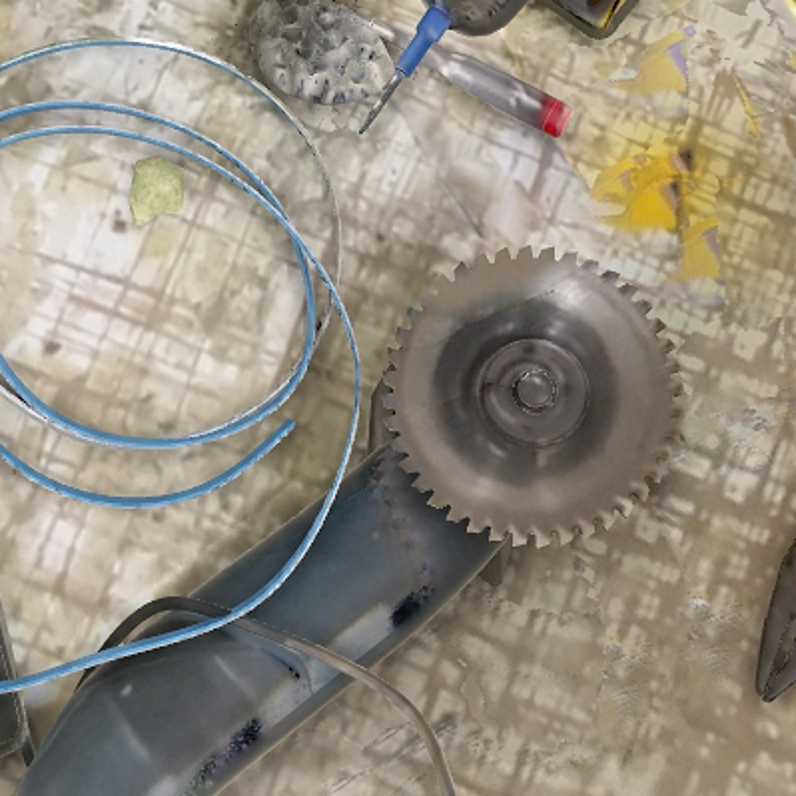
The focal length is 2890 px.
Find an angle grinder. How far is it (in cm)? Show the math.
Location: (529, 392)
Edges: (402, 644), (597, 275)
Size in the image = sqrt((597 - 402)**2 + (644 - 275)**2) = 417 px
Physical size ~ 15.5 cm
Depth = focal length * physical size / size in the image = 2890 * 15.5 / 417 = 107.4 cm
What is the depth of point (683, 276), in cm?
115.9
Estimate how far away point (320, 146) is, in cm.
116.7
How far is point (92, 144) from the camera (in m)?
1.164
